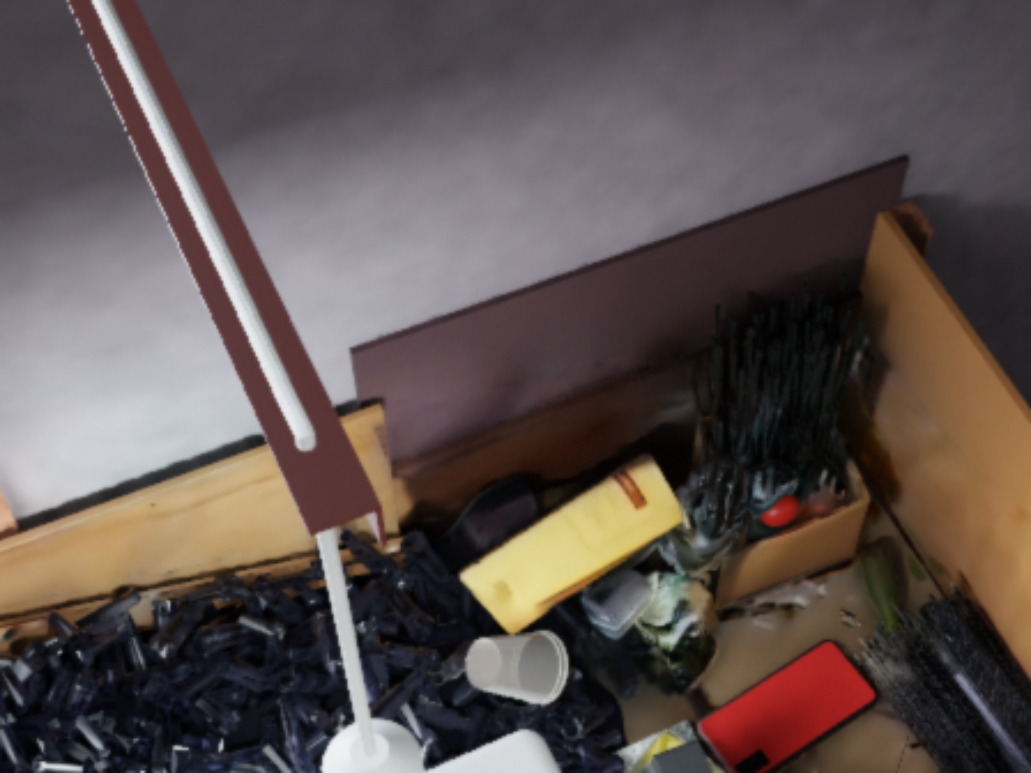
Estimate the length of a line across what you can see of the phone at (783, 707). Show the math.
True size ≈ 8.1 cm
Edge pixels: (763, 678), (811, 749)
Apparent size = √((811 - 763)² + (749 - 678)²) = 86 px
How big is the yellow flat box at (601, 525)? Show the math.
True size ≈ 20.2 cm
Edge pixels: (482, 604), (667, 482)
Apparent size = √((667 - 482)² + (604 - 482)²) = 222 px
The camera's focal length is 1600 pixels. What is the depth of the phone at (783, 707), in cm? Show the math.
Distance from the camera = focal length · true size / apparent size = 1600 · 8.1 / 86 = 150.7 cm
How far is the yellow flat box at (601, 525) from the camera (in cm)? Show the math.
Distance from the camera = focal length · true size / apparent size = 1600 · 20.2 / 222 = 145.6 cm
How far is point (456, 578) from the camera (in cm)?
145.7
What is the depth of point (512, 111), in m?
1.171
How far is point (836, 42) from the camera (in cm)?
128.6
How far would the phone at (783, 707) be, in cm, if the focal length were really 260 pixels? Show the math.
Distance from the camera = focal length · true size / apparent size = 260 · 8.1 / 86 = 24.5 cm
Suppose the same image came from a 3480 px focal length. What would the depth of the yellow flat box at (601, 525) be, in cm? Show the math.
Distance from the camera = focal length · true size / apparent size = 3480 · 20.2 / 222 = 316.6 cm
